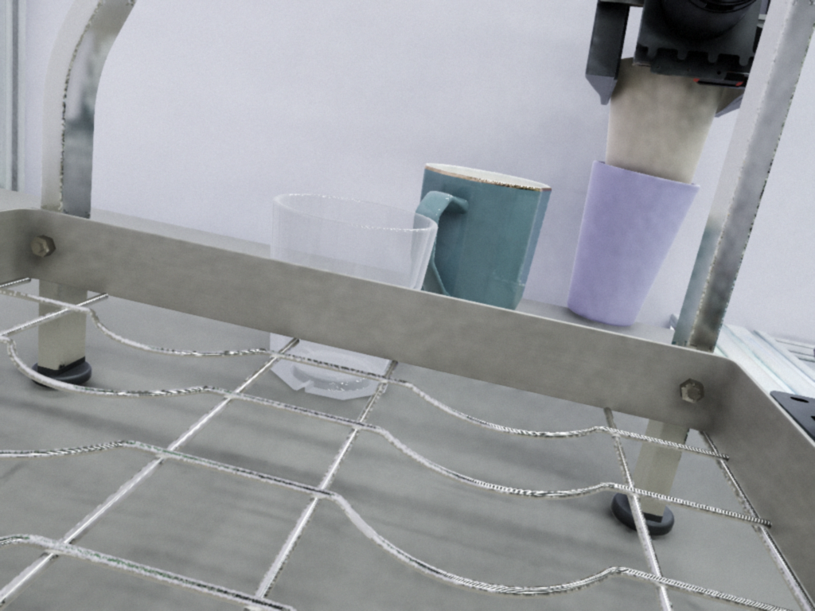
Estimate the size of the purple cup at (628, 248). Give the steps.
True size ≈ 12.8 cm
Endpoints: (610, 325), (646, 175)
Apparent size = √((646 - 610)² + (325 - 175)²) = 154 px
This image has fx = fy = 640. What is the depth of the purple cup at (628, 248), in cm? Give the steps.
Distance from the camera = focal length · true size / apparent size = 640 · 12.8 / 154 = 53.2 cm
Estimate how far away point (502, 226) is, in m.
0.385
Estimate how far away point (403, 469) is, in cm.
26.7
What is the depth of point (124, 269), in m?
0.257
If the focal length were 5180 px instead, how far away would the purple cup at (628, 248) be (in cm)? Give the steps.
Distance from the camera = focal length · true size / apparent size = 5180 · 12.8 / 154 = 430.5 cm
